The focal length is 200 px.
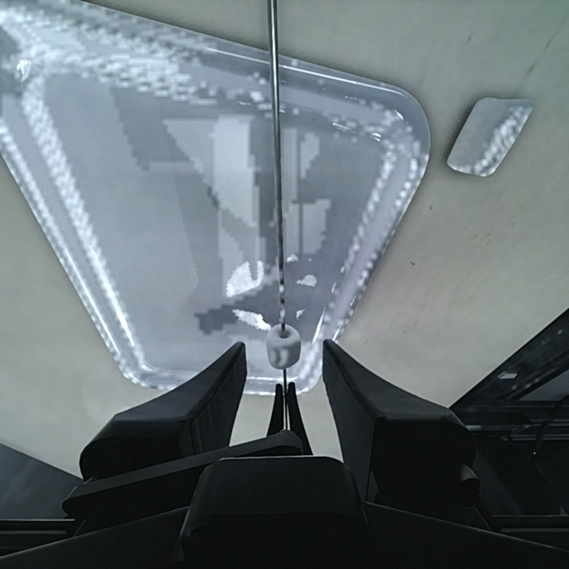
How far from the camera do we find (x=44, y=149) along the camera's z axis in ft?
0.308

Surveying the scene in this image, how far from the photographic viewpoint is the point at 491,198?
0.395 feet

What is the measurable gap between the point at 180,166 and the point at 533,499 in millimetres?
505

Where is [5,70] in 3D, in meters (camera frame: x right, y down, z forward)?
(-0.108, -0.083, 0.077)

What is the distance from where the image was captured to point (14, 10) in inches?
2.60

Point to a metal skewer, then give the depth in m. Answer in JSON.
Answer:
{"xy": [272, 19], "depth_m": 0.051}

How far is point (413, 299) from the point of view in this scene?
6.56 inches

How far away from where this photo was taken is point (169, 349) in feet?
0.618

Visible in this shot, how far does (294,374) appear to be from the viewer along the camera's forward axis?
0.222 m

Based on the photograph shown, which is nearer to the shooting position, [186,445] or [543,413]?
[186,445]

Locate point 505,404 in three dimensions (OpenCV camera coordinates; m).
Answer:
(0.365, 0.198, 0.331)

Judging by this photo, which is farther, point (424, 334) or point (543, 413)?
point (543, 413)

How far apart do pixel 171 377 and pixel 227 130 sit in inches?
8.98

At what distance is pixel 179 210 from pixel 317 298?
110mm

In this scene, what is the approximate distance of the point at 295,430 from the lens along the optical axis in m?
0.142

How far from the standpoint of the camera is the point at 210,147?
3.83 inches

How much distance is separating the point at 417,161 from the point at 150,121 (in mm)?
125
